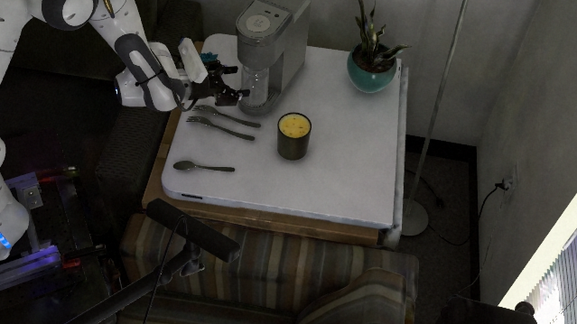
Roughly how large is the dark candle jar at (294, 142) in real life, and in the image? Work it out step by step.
Real size ≈ 12.6 cm
Opposite edges: (294, 113), (294, 160)
Size in pixels = 160 - 113 = 47 px
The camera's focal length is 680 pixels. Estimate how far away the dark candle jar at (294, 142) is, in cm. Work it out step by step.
Depth = focal length · real size / size in pixels = 680 · 12.6 / 47 = 182.3 cm
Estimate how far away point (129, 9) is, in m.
1.43
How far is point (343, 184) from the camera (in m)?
1.79
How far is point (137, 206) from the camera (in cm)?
195.3
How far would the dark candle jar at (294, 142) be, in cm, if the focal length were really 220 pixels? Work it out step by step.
Depth = focal length · real size / size in pixels = 220 · 12.6 / 47 = 59.0 cm
